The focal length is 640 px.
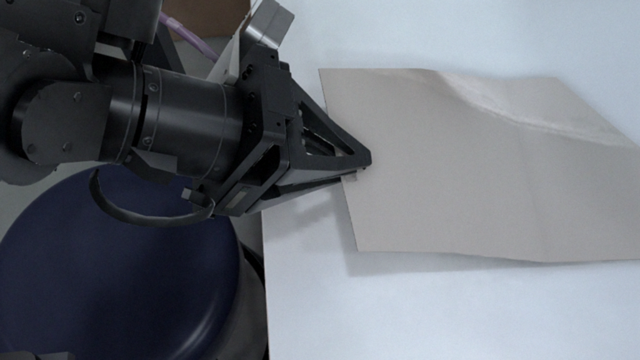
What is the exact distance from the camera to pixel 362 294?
0.439 m

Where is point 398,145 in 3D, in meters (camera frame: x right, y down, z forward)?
(0.053, -0.024, 0.436)

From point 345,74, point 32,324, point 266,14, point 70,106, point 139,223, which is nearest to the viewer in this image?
point 70,106

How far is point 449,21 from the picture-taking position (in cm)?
54.5

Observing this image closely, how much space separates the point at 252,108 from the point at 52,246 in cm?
55.1

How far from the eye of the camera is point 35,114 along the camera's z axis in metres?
0.249

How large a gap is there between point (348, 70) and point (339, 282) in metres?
0.150

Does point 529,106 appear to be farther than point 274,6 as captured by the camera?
Yes

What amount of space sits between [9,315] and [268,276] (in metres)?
0.457

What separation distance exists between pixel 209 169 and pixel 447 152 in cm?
17.3

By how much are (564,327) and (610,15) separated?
0.275 m

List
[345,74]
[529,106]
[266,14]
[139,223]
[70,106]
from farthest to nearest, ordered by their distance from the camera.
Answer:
[529,106] > [345,74] > [266,14] > [139,223] > [70,106]

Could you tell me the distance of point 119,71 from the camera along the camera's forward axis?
32.8cm

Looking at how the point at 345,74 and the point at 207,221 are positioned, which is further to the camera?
the point at 207,221

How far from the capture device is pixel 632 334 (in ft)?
1.365

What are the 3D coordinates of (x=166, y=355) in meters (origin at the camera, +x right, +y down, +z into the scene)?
(-0.173, 0.197, 0.720)

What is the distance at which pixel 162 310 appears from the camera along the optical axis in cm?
74.9

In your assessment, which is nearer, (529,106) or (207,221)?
(529,106)

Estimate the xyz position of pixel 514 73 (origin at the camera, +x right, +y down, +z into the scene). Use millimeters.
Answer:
(156, -86, 516)

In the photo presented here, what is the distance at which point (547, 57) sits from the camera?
0.521 m

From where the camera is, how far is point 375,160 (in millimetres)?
427

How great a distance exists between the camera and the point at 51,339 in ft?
2.424

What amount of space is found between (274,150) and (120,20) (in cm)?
10.6
